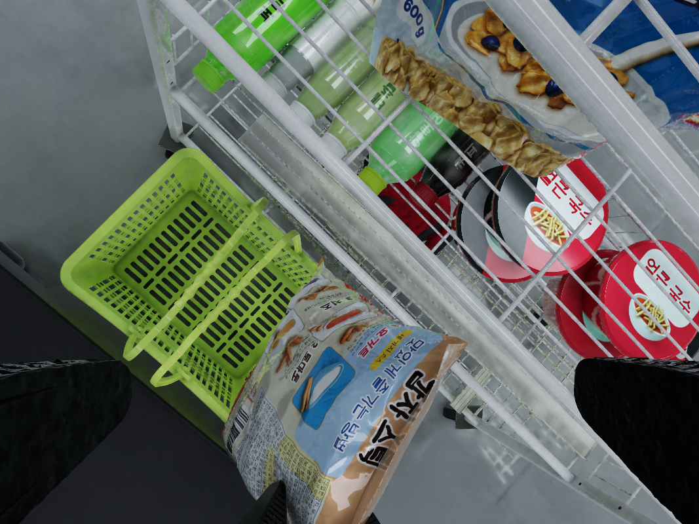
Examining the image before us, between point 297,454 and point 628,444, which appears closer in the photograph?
point 628,444

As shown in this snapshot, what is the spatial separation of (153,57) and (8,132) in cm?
53.9

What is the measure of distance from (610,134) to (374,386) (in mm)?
180

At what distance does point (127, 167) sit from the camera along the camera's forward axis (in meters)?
1.00

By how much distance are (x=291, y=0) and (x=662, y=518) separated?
123.3cm

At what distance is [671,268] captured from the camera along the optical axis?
0.65 metres

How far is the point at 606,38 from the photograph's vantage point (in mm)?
320

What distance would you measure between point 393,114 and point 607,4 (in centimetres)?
16.8

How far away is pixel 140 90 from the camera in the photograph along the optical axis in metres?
1.01

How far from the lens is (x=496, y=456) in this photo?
3.829ft

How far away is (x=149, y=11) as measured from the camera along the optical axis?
0.44m

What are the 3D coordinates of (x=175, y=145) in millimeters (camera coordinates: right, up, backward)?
(-272, 182, -965)

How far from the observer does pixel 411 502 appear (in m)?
1.13

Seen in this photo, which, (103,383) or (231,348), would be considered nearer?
(103,383)

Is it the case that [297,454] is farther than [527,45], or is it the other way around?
[297,454]

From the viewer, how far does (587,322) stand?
0.70 meters

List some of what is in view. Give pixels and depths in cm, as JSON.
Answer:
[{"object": "snack rack", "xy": [555, 31], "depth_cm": 16.5}, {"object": "green basket", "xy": [80, 274], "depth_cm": 85.3}]

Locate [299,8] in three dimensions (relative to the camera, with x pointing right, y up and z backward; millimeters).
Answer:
(-52, 260, -630)
